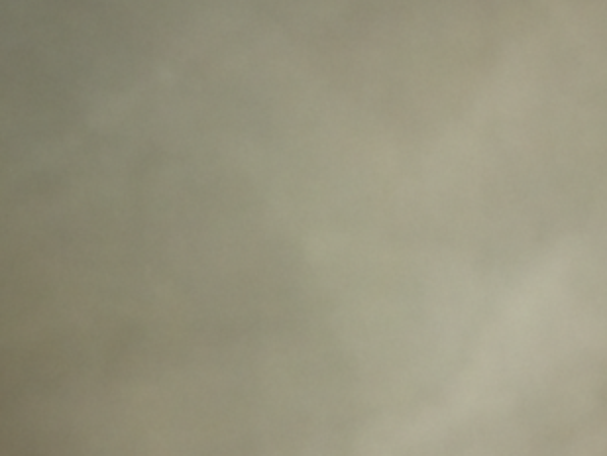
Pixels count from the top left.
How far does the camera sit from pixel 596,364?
0.415 metres

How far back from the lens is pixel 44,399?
0.365 metres

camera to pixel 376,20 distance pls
0.348 metres

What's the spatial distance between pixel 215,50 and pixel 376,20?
0.036 metres

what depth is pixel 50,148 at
0.337 metres

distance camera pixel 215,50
0.339 metres

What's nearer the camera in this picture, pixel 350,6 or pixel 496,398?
pixel 350,6

